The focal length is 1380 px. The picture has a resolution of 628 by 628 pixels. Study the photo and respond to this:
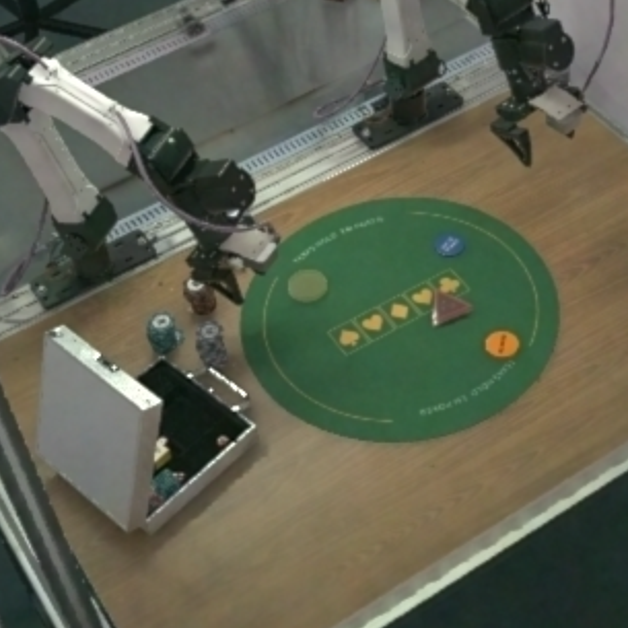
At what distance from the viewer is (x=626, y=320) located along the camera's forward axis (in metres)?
2.042

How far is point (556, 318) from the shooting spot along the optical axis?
2.055m

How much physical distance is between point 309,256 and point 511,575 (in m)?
0.836

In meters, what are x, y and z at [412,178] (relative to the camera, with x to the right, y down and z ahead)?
(0.165, -0.228, 2.288)

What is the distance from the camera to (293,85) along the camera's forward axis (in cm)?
248.6

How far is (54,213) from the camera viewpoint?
2088 millimetres

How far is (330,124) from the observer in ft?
7.887

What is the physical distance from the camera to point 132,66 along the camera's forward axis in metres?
2.567

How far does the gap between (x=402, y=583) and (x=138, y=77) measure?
117.1 cm

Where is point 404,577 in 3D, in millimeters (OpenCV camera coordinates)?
(118, 340, 1803)

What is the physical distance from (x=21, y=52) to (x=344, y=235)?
1.953 feet

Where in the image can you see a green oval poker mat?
(388,369)

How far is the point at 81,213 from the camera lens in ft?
6.794

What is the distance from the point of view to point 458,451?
192.1 centimetres
